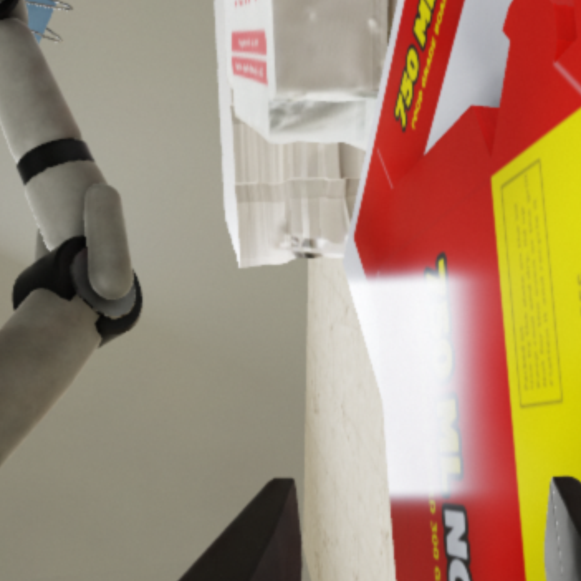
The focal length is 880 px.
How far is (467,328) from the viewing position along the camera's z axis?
0.874 feet

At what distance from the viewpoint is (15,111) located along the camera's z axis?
77.5 cm

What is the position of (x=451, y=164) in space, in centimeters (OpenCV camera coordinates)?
(5.1, -3.9, 27.8)

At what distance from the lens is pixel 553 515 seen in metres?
0.105

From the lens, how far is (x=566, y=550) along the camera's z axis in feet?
0.316

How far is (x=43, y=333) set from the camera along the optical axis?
26.29 inches

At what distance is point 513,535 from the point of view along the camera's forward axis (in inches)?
9.28

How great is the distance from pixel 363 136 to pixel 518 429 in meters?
0.505

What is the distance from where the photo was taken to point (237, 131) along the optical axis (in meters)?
1.950

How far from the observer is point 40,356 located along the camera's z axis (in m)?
0.651

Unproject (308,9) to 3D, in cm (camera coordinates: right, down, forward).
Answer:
(1.4, -19.5, 62.8)

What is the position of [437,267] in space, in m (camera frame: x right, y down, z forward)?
(0.049, -0.007, 0.291)

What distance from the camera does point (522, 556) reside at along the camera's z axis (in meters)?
0.231
